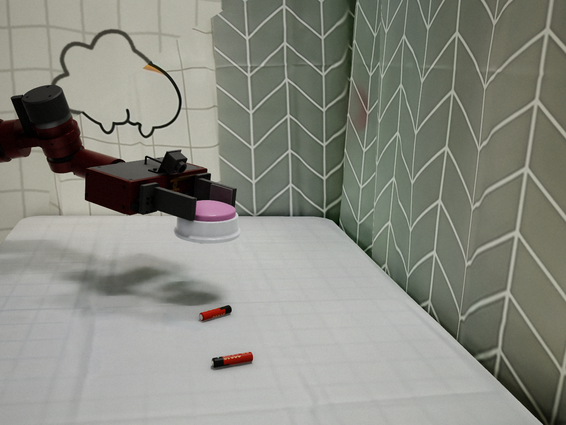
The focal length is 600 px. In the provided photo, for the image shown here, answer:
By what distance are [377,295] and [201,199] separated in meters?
0.280

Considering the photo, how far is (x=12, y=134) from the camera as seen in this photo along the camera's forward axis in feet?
2.825

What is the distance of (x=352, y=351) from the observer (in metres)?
0.676

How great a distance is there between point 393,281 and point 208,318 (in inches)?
12.19

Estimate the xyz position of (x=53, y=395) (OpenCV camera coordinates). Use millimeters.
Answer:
(-213, 170, 557)

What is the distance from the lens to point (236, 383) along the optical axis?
59.6 cm

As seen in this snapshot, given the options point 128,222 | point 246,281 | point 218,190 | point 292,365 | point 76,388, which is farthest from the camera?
point 128,222

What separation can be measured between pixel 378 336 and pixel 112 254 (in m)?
0.458

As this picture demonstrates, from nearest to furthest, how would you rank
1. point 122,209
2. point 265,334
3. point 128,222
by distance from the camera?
1. point 265,334
2. point 122,209
3. point 128,222

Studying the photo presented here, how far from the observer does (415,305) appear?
817mm

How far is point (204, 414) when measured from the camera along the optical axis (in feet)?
1.775

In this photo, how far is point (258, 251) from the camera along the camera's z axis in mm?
1010

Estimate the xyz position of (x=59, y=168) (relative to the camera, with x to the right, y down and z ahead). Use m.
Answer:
(-0.331, -0.065, 0.892)

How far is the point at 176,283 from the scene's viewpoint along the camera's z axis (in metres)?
0.845

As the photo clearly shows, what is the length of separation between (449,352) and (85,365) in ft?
1.311

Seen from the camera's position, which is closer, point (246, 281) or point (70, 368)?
point (70, 368)

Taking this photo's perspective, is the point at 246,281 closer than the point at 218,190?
No

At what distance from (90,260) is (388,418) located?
54.7 cm

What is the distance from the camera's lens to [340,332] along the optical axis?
0.722 meters

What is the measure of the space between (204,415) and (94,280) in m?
0.368

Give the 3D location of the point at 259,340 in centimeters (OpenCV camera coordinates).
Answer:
(-2.7, 14.7, 68.9)

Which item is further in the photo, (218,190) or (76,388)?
(218,190)

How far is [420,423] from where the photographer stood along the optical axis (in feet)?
1.795
